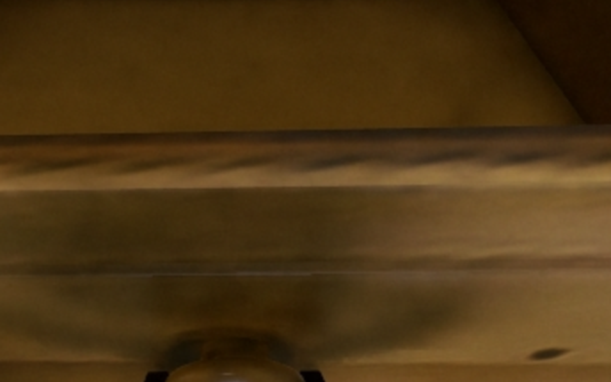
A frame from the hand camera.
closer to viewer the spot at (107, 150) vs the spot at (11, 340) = The spot at (107, 150)
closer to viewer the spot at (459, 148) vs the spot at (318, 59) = The spot at (459, 148)
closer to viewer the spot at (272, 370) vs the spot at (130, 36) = The spot at (272, 370)
